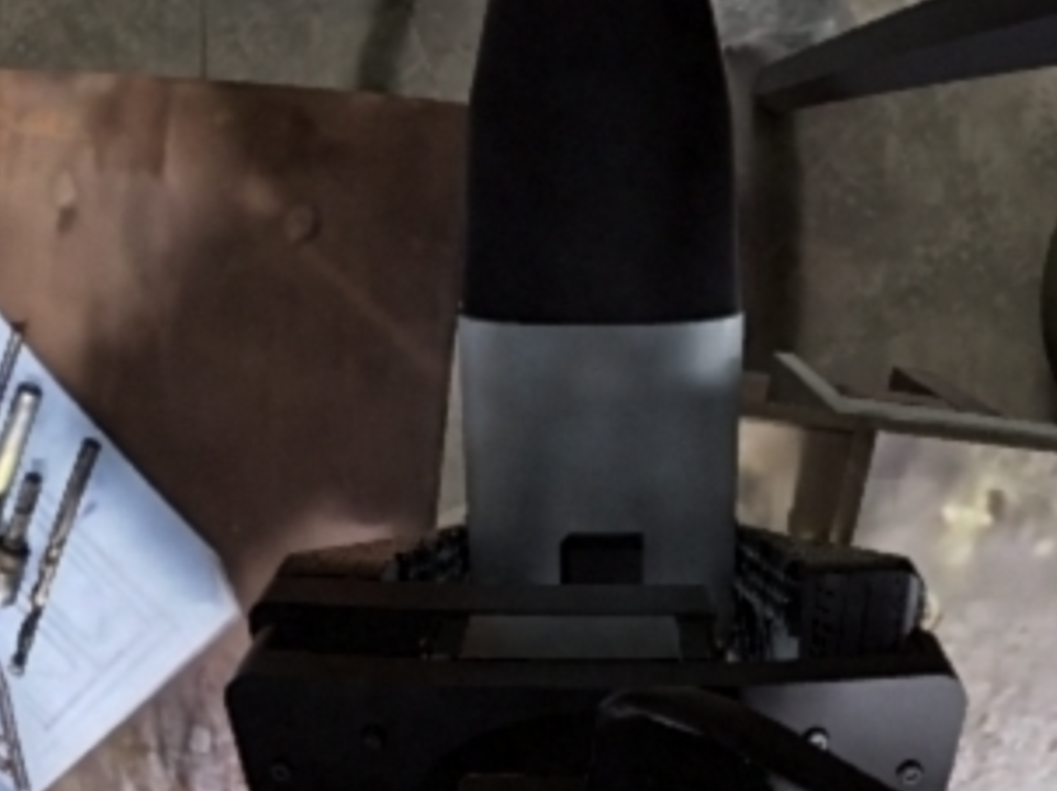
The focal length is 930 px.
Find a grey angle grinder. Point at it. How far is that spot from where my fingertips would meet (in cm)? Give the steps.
Where the fingertips would meet: pixel (602, 547), depth: about 21.9 cm
Grey angle grinder: pixel (600, 106), depth: about 16.0 cm
Ahead = object depth - fingertip depth = 16.0 - 21.9 = -5.9 cm
Right of the fingertips: about 0.0 cm
Down from the fingertips: about -8.9 cm
Total distance = sqrt(ahead^2 + right^2 + down^2) = sqrt((-5.9)^2 + 0.0^2 + (-8.9)^2) = 10.7 cm
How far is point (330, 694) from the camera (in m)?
0.114
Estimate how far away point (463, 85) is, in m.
1.051
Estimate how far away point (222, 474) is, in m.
0.244
